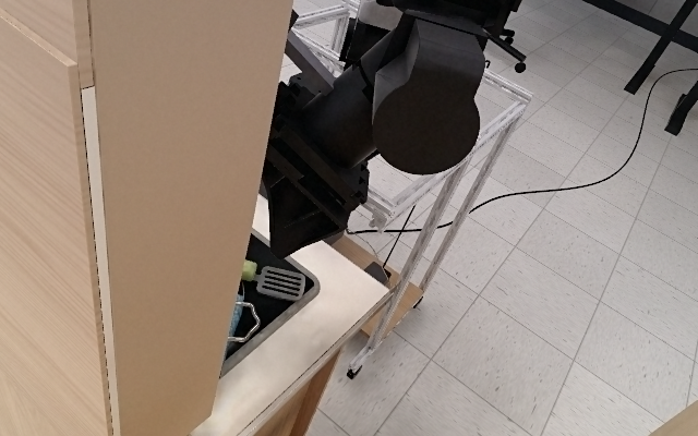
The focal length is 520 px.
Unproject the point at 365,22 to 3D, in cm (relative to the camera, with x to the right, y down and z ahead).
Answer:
(1.9, -22.5, 59.8)

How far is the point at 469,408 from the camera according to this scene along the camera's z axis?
124.1cm

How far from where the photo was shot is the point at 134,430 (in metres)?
0.29

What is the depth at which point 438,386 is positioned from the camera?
126.4 cm

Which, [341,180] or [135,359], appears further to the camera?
[341,180]

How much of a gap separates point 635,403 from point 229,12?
1557 mm

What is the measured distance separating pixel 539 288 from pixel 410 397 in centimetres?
63.2

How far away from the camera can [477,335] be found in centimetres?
141.5

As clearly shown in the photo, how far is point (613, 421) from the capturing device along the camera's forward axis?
1320mm

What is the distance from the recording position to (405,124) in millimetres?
275

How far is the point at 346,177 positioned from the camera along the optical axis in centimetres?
36.9

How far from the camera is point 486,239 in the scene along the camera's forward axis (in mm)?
1733

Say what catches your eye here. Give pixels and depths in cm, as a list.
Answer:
- slotted spatula (259, 279): 47.7 cm

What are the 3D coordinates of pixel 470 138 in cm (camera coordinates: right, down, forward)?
(6.5, -4.2, 27.9)

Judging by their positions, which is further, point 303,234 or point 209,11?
point 303,234

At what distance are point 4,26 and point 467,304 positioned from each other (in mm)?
1444

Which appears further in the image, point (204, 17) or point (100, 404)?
point (100, 404)

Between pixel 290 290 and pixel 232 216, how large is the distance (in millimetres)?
251
